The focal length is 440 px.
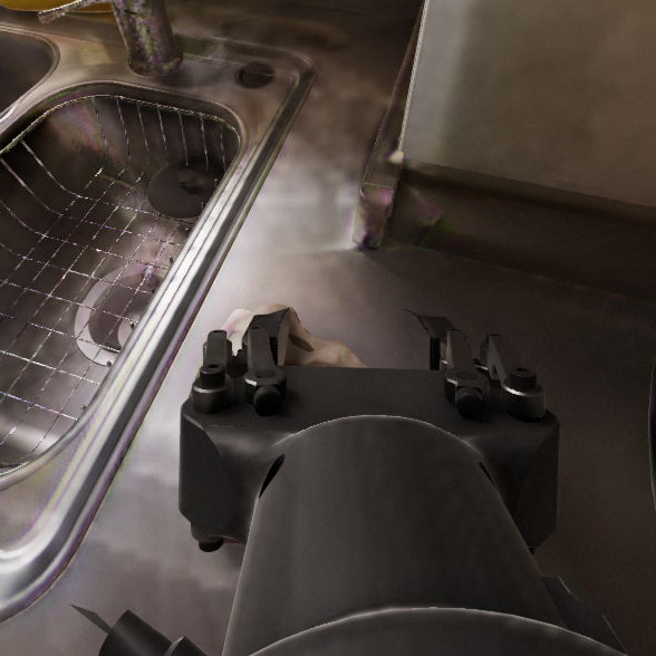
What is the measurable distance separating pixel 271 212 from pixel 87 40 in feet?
1.039

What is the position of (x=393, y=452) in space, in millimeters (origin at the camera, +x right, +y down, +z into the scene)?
(10, 16, 84)

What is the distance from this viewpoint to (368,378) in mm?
139

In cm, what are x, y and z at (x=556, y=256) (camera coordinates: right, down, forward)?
(13.0, -5.0, 25.5)

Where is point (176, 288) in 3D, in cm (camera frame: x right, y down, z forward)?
(-9.5, -3.4, 28.1)

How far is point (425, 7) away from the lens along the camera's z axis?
0.153 meters

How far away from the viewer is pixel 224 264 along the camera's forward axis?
27.5cm

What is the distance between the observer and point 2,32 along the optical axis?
386mm

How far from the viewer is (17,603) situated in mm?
218

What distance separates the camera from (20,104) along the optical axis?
0.342 m

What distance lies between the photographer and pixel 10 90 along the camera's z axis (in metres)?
0.461

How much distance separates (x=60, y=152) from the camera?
38.7 centimetres

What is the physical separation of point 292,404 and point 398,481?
0.051m

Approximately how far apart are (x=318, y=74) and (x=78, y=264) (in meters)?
0.316

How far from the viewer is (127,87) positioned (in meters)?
0.354

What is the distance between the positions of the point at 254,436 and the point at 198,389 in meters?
0.018
